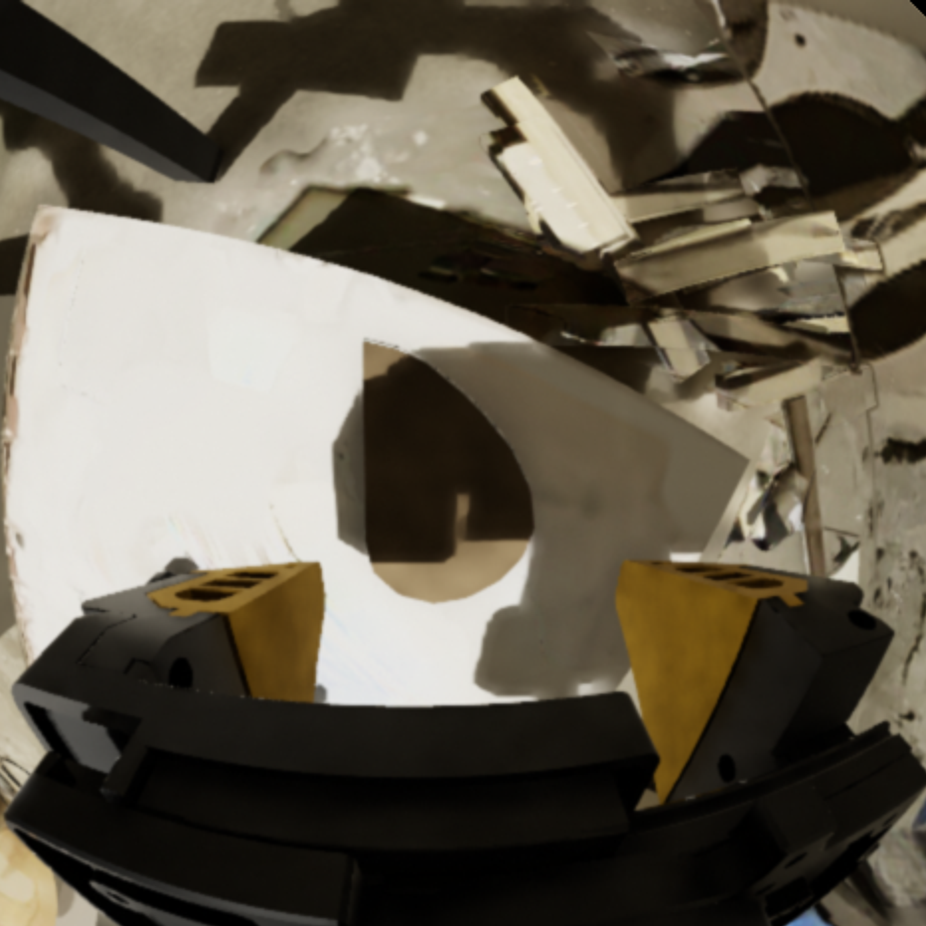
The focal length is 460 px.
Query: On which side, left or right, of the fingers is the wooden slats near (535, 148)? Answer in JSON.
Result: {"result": "right"}
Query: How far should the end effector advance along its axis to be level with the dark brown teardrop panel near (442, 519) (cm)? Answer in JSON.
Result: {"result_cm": 3.4}
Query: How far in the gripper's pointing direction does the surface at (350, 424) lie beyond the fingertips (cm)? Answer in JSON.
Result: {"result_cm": 3.7}
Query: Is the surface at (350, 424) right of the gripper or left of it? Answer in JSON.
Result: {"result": "left"}
